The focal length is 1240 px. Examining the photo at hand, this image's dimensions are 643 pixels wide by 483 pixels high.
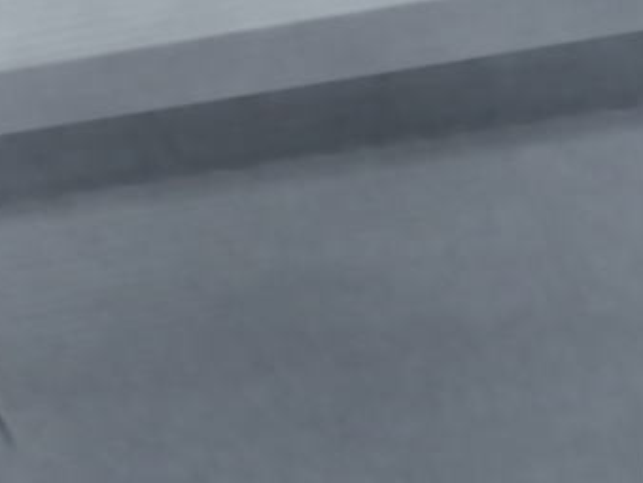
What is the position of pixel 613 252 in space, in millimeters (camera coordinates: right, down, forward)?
(89, 3, 379)

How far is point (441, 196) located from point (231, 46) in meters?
0.081

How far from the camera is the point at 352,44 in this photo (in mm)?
323

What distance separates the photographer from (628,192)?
0.365 metres

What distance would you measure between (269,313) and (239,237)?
31 millimetres

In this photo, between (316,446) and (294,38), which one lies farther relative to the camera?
(316,446)

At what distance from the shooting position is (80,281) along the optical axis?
0.379m

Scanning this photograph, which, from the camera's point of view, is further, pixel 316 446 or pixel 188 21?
pixel 316 446

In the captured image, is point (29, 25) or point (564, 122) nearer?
point (29, 25)

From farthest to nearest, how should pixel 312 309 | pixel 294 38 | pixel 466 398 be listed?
pixel 466 398
pixel 312 309
pixel 294 38

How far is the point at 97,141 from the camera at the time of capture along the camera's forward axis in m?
0.349

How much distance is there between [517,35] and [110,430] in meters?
0.194

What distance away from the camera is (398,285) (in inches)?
15.11

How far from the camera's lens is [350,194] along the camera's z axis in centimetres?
36.2

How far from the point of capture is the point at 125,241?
1.215 ft

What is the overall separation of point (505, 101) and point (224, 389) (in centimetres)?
13.6

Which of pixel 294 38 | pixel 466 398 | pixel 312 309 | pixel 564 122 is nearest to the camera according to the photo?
pixel 294 38

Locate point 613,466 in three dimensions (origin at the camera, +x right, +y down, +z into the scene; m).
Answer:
(0.103, 0.079, 0.437)

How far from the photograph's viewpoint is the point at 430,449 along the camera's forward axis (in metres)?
0.429

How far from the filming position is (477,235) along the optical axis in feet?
1.224

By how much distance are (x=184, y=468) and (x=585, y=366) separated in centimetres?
14.1

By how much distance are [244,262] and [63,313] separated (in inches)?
2.37

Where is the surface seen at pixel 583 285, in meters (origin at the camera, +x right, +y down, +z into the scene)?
(0.082, 0.014, 0.386)
